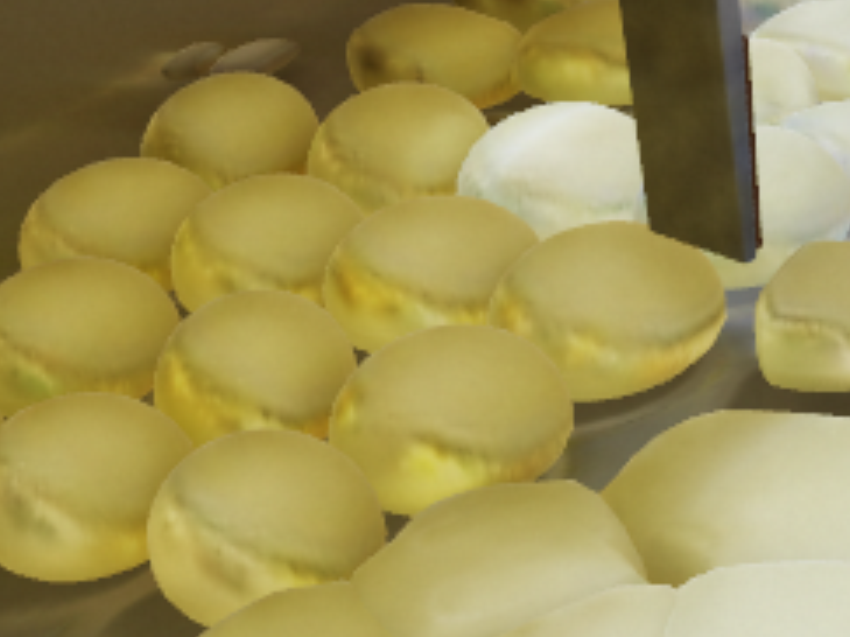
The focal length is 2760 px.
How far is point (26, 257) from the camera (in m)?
0.70
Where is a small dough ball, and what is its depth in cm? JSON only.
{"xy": [57, 481], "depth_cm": 55.7}
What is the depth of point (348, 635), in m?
0.47
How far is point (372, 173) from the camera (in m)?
0.70
